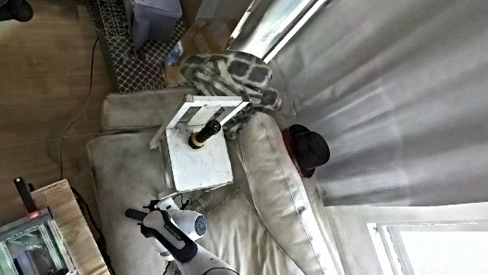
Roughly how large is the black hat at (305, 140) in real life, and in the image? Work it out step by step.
True size ≈ 22.4 cm
Edges: (297, 124), (318, 166)
Size in the image = √((318 - 297)² + (166 - 124)²) = 47 px
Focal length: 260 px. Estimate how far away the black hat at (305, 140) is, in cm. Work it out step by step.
Distance from the camera = focal length × true size / size in the image = 260 × 22.4 / 47 = 123.9 cm
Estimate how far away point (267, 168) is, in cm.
116.0
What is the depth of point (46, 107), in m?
1.495
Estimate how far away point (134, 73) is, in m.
1.777
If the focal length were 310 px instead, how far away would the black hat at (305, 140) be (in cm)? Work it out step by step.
Distance from the camera = focal length × true size / size in the image = 310 × 22.4 / 47 = 147.7 cm
